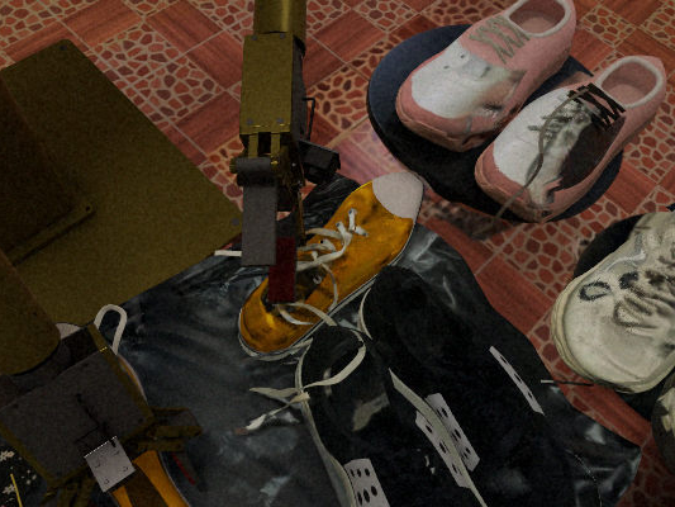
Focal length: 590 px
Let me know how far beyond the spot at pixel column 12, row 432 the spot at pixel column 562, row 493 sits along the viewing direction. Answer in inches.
by 5.5 inches
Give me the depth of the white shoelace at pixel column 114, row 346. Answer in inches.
Close to 23.7 inches.
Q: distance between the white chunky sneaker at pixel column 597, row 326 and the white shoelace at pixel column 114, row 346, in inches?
I'd say 19.2 inches.
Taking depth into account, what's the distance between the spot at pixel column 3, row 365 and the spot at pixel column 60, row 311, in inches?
~16.5 inches
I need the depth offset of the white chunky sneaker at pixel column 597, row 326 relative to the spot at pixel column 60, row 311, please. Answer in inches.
Looks like -8.2 inches.
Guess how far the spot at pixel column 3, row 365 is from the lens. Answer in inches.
16.1 inches, roughly.
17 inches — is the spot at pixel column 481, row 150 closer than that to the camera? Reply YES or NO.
NO
